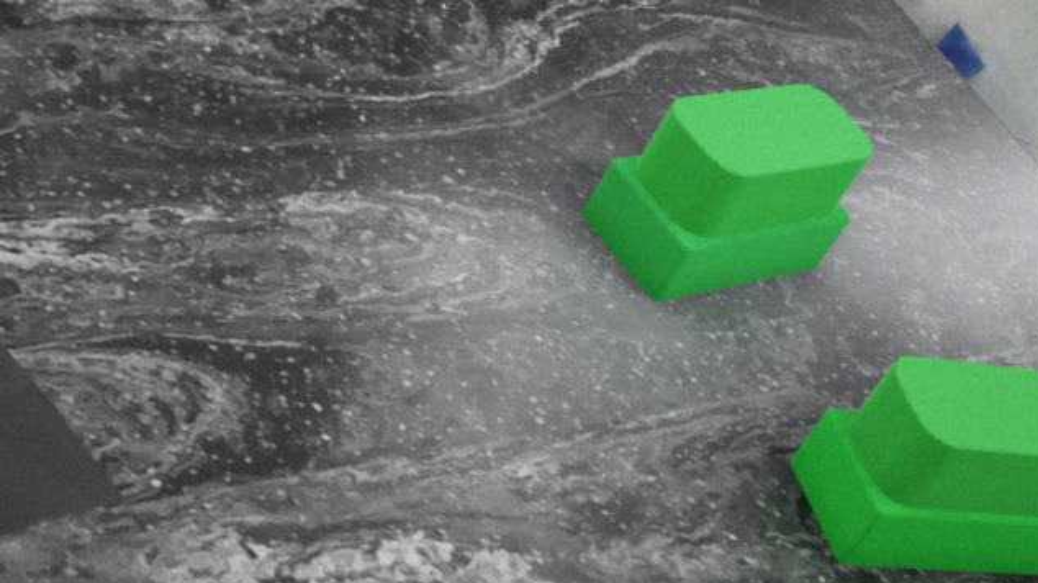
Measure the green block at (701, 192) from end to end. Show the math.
Real span: about 7.2 cm
Edge pixels: (584, 217), (869, 157)
Span in pixels = sqrt((869 - 584)^2 + (217 - 157)^2) = 291 px
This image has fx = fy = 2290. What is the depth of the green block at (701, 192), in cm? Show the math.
Depth = focal length * real span / span in pixels = 2290 * 7.2 / 291 = 56.7 cm
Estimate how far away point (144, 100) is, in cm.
51.0
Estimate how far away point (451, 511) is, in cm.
46.2
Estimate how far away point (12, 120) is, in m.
0.484
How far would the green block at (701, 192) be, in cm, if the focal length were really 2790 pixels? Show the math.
Depth = focal length * real span / span in pixels = 2790 * 7.2 / 291 = 69.0 cm
